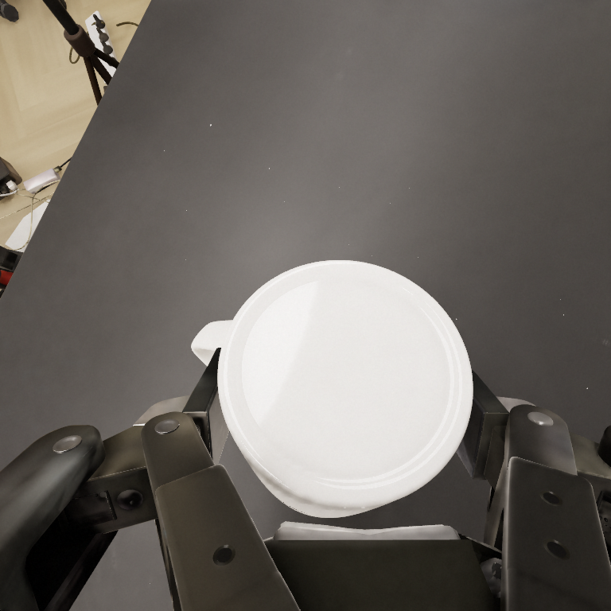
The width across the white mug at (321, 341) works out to 6.6 cm.
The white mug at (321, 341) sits 9.7 cm from the camera.
